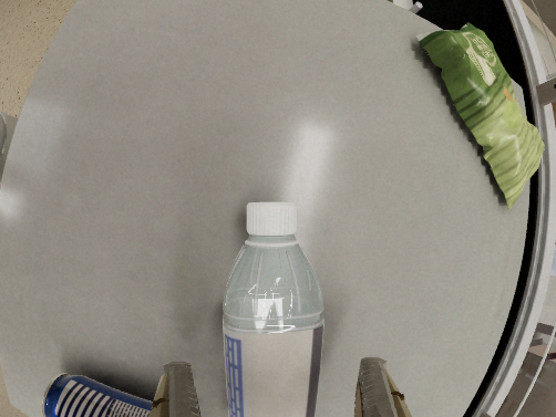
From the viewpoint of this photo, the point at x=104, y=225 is 17.0 centimetres away.
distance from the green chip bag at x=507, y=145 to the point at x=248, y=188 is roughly 26.4 centimetres
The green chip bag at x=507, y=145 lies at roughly 19.3 centimetres from the camera.
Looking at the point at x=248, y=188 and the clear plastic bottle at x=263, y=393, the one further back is the point at x=248, y=188.
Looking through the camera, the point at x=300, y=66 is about 19.2 centimetres away.
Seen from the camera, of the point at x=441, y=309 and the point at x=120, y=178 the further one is the point at x=441, y=309.
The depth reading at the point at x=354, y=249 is 19.6 centimetres.
